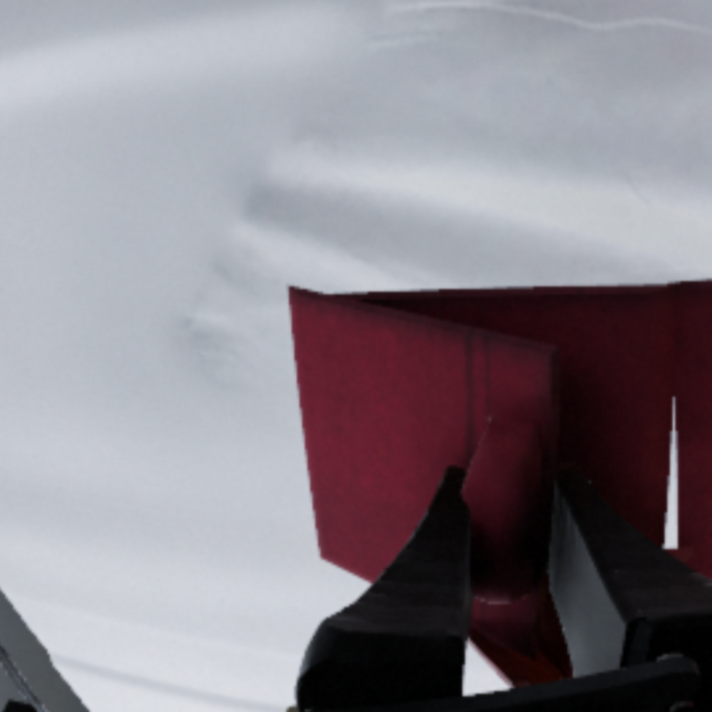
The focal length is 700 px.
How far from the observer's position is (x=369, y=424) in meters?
0.165

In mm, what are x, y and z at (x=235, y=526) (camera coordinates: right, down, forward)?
(-162, 221, 896)

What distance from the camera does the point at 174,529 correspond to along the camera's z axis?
3.056 ft

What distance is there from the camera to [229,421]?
2.604 feet

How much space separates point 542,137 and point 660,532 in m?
0.443

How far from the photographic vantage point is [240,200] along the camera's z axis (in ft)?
2.114

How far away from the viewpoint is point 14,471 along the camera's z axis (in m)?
0.973

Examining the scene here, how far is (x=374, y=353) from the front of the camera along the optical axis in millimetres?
156

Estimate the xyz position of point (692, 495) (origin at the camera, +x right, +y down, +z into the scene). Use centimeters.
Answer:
(8.2, 3.5, 15.6)

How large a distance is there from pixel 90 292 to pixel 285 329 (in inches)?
9.27

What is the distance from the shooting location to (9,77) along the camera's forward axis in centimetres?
60.8

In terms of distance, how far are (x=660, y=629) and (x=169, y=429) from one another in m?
0.796

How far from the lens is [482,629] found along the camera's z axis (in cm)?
16.4

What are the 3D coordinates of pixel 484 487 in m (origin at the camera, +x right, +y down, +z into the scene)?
(0.024, 0.024, 0.127)

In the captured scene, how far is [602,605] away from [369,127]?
1.748 feet

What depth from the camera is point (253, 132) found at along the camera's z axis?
0.604 metres

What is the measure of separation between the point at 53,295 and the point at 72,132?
204 millimetres
